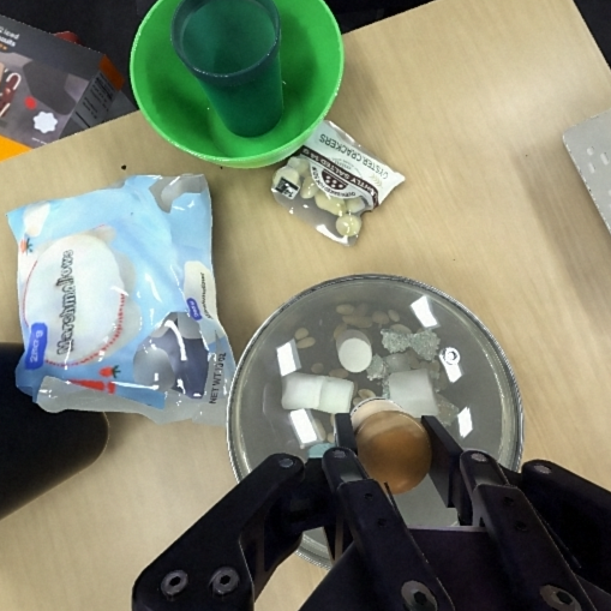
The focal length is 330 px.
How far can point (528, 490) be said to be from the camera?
0.342 feet

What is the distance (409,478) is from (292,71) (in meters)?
0.330

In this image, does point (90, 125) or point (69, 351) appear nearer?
point (69, 351)

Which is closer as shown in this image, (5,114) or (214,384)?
(214,384)

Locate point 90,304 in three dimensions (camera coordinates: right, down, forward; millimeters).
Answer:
(-138, -1, 220)

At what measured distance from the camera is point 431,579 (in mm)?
63

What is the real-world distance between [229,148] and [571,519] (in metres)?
0.330

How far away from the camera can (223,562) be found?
0.241 feet

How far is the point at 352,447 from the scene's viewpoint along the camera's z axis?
0.413ft

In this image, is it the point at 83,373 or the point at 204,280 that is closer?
the point at 83,373

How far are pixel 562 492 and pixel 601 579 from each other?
0.82 inches

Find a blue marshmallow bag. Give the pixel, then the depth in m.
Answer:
(87, 315), 0.215 m

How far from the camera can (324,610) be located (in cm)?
6.4

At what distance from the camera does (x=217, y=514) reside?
87mm

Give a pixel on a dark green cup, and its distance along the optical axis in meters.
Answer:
(207, 29), 0.251 meters

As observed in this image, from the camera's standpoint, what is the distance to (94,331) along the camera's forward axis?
0.212 meters

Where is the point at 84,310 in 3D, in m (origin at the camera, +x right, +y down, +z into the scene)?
(-0.140, 0.003, 0.217)

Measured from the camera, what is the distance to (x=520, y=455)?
0.597 ft

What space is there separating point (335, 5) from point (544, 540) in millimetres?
473
